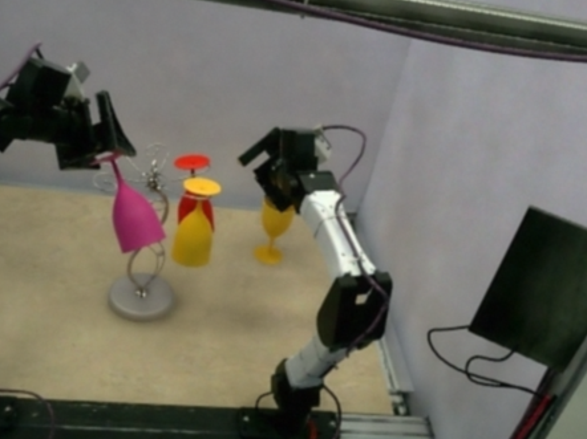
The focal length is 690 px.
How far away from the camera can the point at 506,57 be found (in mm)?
1256

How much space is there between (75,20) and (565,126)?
1.149 meters

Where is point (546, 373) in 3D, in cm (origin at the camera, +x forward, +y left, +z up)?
(96.7, -34.9, -21.2)

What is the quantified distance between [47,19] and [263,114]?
0.580 metres

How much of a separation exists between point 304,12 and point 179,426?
950 mm

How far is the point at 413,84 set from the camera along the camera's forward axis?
1717 mm

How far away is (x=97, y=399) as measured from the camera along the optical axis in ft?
4.368

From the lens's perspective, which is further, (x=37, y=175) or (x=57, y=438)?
(x=37, y=175)

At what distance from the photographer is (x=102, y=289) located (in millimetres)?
1582

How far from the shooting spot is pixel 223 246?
180.5cm

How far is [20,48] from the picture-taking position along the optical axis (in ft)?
5.466

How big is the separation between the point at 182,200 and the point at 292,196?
0.380 m

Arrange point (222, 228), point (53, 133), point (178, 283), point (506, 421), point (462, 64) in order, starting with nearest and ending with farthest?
point (53, 133), point (506, 421), point (462, 64), point (178, 283), point (222, 228)

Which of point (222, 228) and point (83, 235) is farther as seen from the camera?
point (222, 228)

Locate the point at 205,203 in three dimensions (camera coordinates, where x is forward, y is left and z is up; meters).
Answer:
(1.489, 0.190, 0.034)

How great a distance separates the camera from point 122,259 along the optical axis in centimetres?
168.2

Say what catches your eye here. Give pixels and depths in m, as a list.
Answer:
- pink wine glass (136, 214): 1.183 m
- yellow wine glass (193, 226): 1.400 m
- silver wine glass rack (142, 307): 1.528 m

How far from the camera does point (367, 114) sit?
187.2 cm
